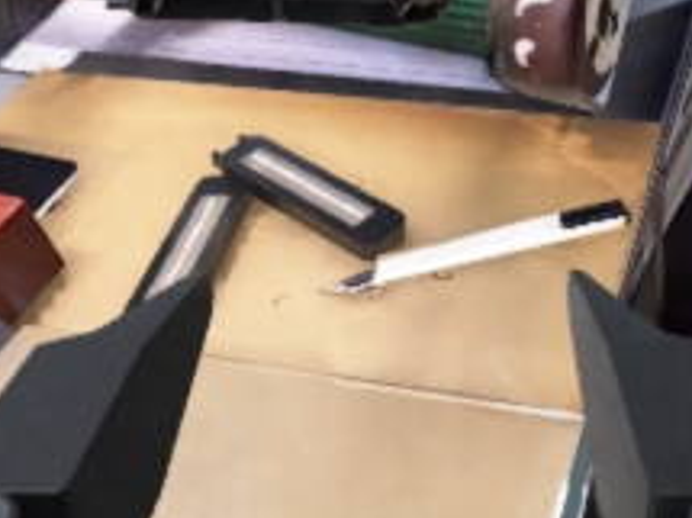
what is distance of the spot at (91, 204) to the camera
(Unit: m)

0.576 meters.

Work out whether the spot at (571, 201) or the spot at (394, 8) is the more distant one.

The spot at (571, 201).

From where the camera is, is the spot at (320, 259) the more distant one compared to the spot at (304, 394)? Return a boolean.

True

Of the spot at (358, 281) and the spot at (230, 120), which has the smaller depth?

The spot at (358, 281).

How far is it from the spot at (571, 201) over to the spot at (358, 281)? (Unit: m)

0.118 meters.

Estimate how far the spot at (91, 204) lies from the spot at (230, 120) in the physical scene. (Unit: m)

0.097 meters.

